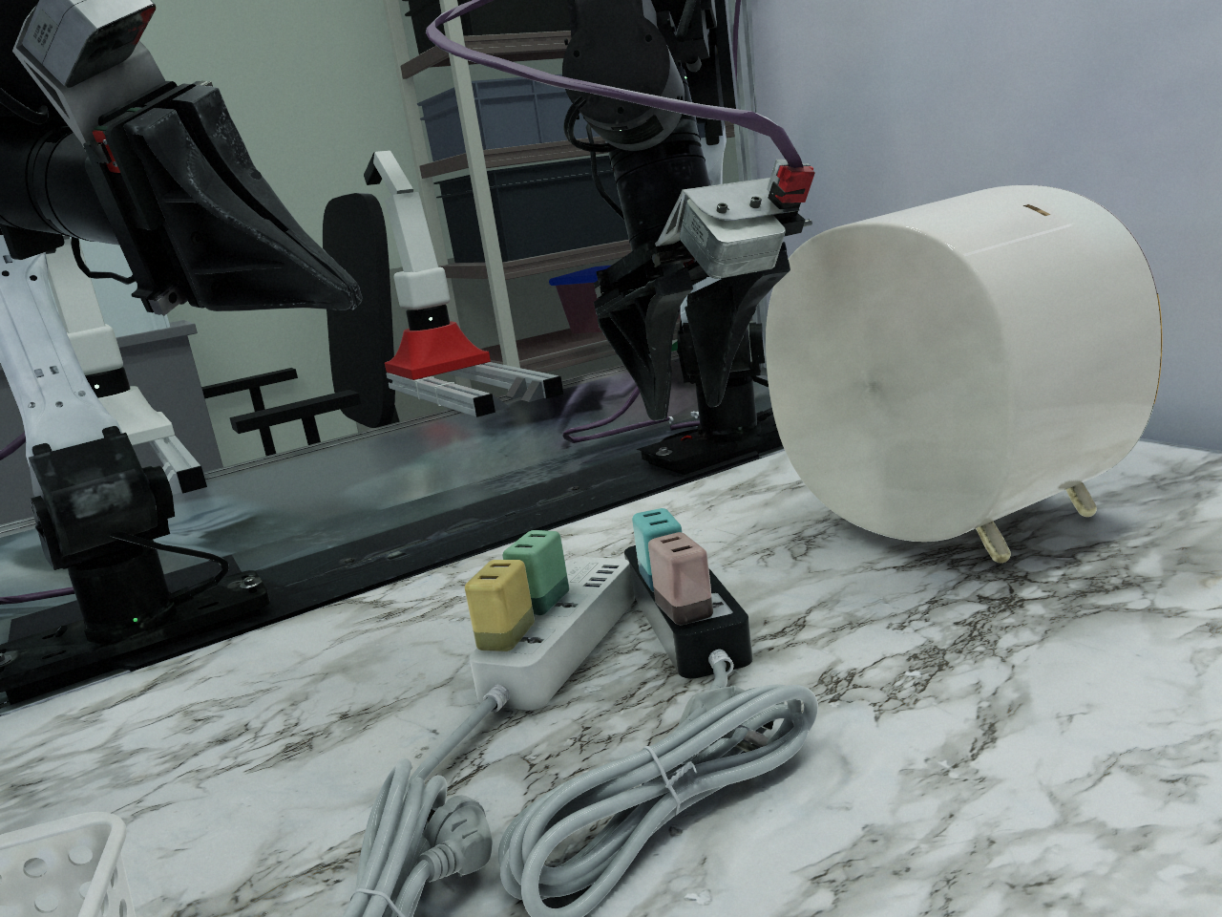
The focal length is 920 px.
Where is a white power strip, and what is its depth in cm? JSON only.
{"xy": [562, 638], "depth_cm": 58.4}
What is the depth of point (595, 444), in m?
1.11
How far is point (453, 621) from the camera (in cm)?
69.8
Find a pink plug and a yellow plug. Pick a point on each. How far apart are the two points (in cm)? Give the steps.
Pink plug: at (668, 565), depth: about 55.9 cm
Yellow plug: at (492, 627), depth: about 56.5 cm
Difference across the image: about 11.5 cm
Depth difference = 56.5 - 55.9 = 0.6 cm
Straight-line distance = sqrt(difference across the image^2 + depth difference^2) = sqrt(11.5^2 + 0.6^2) = 11.5 cm
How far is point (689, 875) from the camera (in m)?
0.41
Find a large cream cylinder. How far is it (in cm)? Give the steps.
Location: (1046, 294)
Opposite edges: (927, 203), (1006, 514)
Apparent size = sqrt((1006 - 927)^2 + (514 - 203)^2) = 321 px
Physical size: about 22.0 cm
Depth = focal length * physical size / apparent size = 920 * 22.0 / 321 = 63.1 cm
